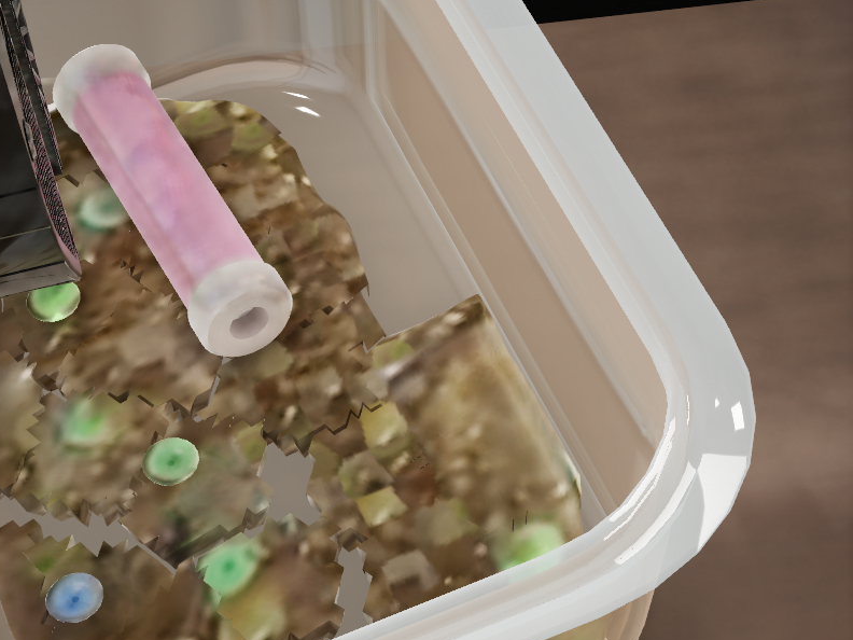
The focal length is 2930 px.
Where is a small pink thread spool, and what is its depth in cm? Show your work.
Pixel: (233, 275)
Opposite edges: (134, 223), (207, 176)
Size in the image = sqrt((207 - 134)^2 + (223 - 176)^2) = 87 px
Physical size ≈ 1.2 cm
Distance from the camera = focal length * physical size / size in the image = 2930 * 1.2 / 87 = 40.4 cm
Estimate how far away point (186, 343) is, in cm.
41.6
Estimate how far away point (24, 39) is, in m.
0.41
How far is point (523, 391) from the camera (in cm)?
40.3
